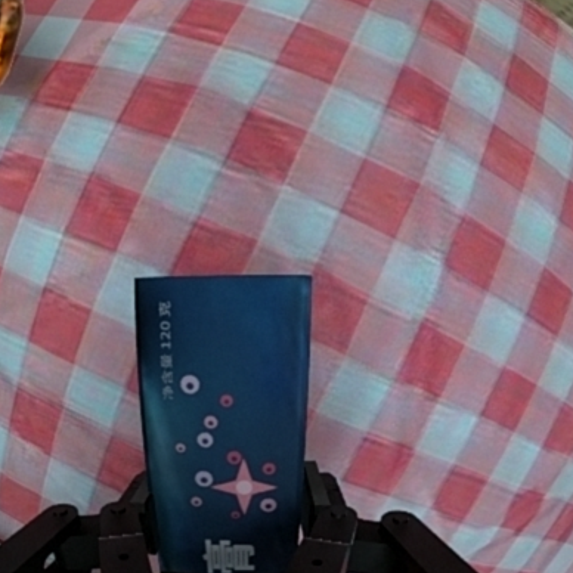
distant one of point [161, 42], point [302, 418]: point [161, 42]
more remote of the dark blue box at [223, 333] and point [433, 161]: point [433, 161]
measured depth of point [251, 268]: 18.5 cm
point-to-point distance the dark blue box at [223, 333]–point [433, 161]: 14.6 cm
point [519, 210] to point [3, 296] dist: 28.8 cm
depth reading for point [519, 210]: 19.7 cm
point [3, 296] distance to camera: 17.5 cm
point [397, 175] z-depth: 19.0 cm
